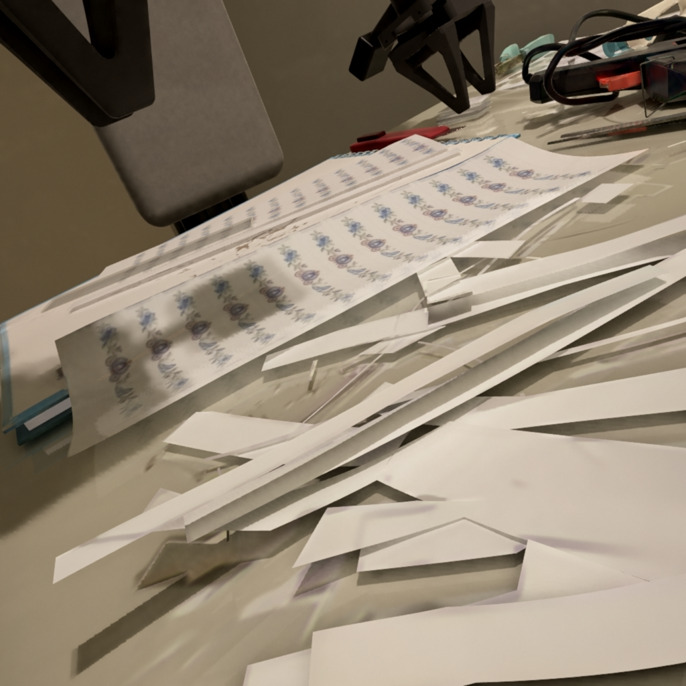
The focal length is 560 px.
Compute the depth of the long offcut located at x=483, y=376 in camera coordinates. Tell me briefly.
Around 163 mm.

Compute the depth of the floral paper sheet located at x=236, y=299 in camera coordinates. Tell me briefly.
Around 288 mm.

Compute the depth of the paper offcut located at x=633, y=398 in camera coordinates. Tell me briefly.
Around 140 mm.

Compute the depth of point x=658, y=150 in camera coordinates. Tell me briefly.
Around 297 mm.

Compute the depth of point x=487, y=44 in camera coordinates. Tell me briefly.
Around 550 mm.

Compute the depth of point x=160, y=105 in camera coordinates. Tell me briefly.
Around 554 mm.

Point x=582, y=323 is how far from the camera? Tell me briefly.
170 mm or so.

